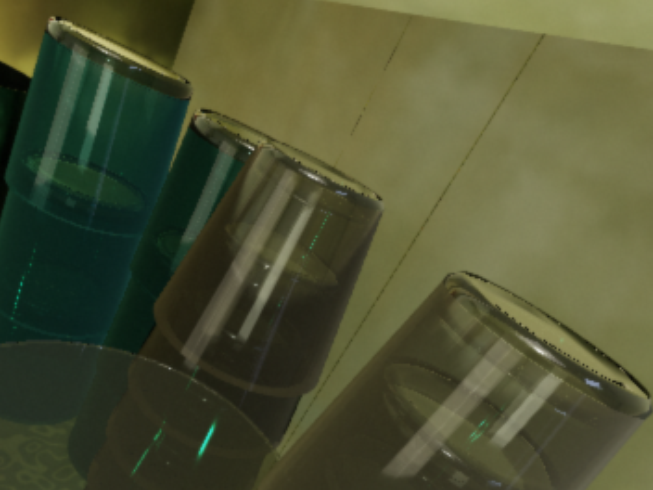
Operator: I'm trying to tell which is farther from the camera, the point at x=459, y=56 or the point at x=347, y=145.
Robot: That's the point at x=347, y=145.
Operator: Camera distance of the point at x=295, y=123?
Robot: The depth is 33.9 centimeters.
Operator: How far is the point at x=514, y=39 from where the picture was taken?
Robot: Roughly 21.1 centimeters from the viewpoint.
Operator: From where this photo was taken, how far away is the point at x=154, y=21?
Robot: It's about 67.6 centimeters away.
